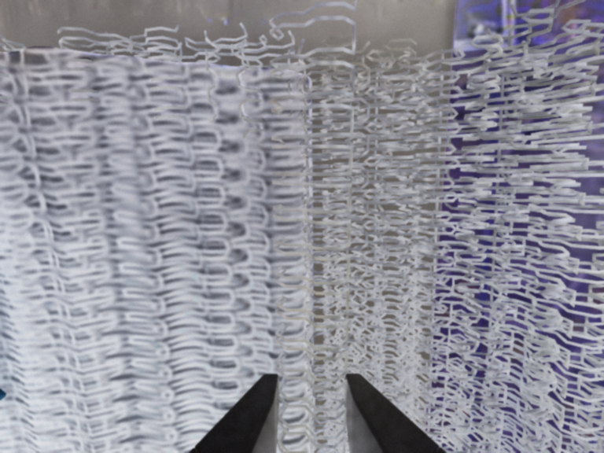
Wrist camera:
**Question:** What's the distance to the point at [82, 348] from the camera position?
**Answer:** about 4.5 in

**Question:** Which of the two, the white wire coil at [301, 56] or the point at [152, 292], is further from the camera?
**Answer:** the point at [152, 292]

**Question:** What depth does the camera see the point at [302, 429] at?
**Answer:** about 4.9 in

